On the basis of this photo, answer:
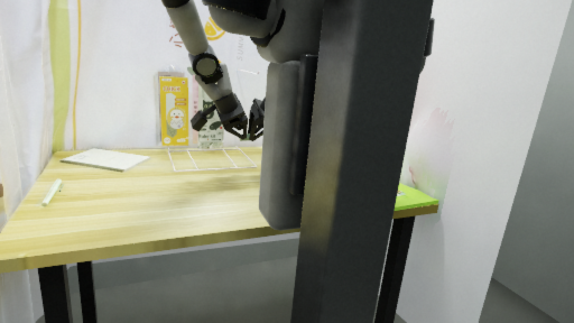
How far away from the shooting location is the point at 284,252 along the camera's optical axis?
2026mm

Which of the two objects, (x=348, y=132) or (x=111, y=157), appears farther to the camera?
(x=111, y=157)

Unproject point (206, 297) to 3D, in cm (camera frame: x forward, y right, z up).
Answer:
(167.8, -36.3, -61.7)

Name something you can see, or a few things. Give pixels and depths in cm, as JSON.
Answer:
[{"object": "pale green pen", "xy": [53, 188], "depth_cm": 88.3}, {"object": "pale green notebook", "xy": [83, 159], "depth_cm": 111.0}, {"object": "yellow chick package", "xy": [173, 85], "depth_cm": 108.6}]

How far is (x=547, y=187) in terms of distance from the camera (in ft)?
5.687

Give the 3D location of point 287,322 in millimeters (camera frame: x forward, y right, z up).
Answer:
(1572, 2, -682)

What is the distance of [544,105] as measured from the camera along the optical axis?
172.9 cm

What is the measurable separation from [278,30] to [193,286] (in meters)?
1.498

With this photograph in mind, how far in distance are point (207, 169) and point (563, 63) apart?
1.623m

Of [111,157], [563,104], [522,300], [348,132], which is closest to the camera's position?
[348,132]

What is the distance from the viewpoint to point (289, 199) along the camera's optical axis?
61.9 centimetres

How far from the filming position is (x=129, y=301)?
1617mm

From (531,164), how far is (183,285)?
1770 millimetres

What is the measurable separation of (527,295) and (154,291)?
1813 millimetres

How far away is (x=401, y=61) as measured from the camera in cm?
45.5

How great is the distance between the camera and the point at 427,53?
62.8 cm

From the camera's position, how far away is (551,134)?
1.708 metres

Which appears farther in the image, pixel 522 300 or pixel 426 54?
pixel 522 300
